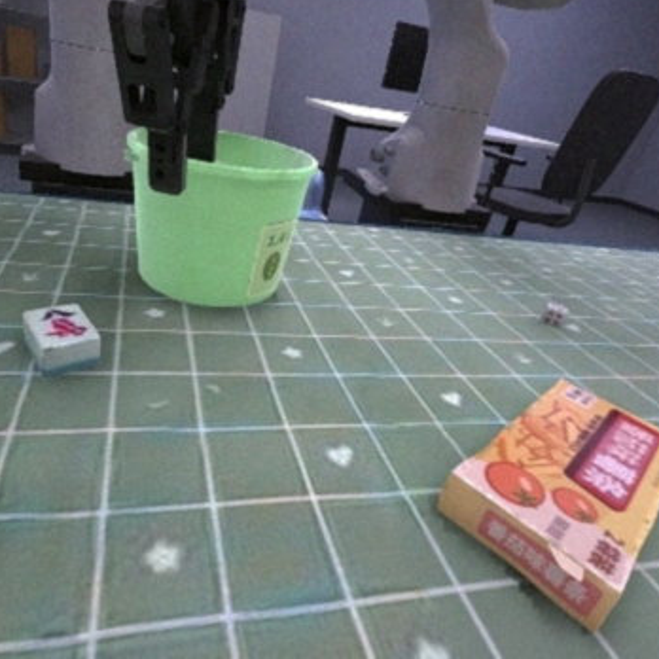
[request] teleop here, will the white mahjong tile fit between the pads at 10 cm open?
[reply] yes
[request] how far is the white mahjong tile at (x=65, y=347) from the green bucket at (x=241, y=213) in real life
[reply] approx. 14.5 cm
[request] Where along the depth axis is the green bucket, counting from the camera?
[reply] approx. 34.1 cm
